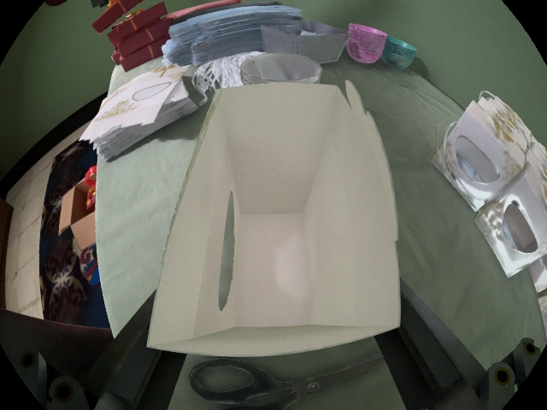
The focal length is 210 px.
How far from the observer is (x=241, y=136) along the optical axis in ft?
0.318

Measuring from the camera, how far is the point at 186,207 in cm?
5.1

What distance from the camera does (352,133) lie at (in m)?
0.069

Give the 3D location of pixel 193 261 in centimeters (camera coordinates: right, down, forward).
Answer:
(-2.3, 1.6, 5.6)

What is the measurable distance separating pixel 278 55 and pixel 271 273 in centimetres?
22.7

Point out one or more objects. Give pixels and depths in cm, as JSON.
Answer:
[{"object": "white floral paper", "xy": [131, 98], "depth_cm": 22.3}, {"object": "white gift box", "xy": [329, 170], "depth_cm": 10.1}, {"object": "grey plastic basket", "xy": [324, 47], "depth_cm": 29.0}, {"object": "dark red gift box", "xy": [154, 32], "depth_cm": 33.0}]

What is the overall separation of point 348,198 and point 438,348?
0.061m

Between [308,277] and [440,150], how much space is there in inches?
8.29

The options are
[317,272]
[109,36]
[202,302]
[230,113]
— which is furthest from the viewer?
[109,36]

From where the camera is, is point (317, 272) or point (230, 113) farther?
point (317, 272)

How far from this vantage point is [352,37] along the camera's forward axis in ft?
0.999

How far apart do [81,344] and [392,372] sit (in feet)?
1.525

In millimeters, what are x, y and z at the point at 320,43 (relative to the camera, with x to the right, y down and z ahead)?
(81, -274, 281)

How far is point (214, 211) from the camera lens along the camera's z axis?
77mm

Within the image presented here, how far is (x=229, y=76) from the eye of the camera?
279mm

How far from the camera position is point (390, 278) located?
0.134 ft

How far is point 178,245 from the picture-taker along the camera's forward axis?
0.153 feet

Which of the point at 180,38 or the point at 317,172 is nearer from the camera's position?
the point at 317,172
